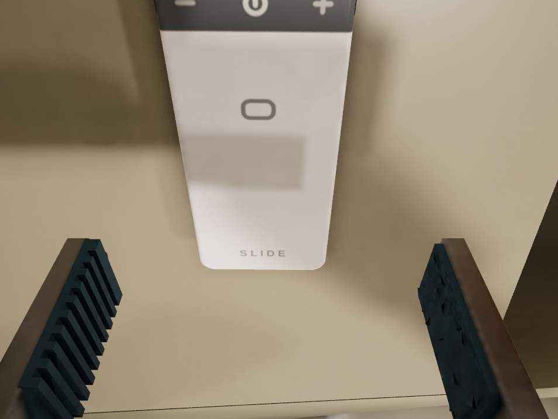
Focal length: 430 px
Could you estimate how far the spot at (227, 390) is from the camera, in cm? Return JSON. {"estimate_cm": 31.9}
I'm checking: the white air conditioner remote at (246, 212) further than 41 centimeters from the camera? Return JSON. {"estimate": false}
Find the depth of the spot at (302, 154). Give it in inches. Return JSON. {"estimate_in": 6.0}
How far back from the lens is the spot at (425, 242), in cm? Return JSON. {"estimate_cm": 21.1}
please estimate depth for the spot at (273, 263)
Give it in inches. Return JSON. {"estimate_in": 7.6}
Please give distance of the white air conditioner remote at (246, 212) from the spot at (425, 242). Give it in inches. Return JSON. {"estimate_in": 3.7}
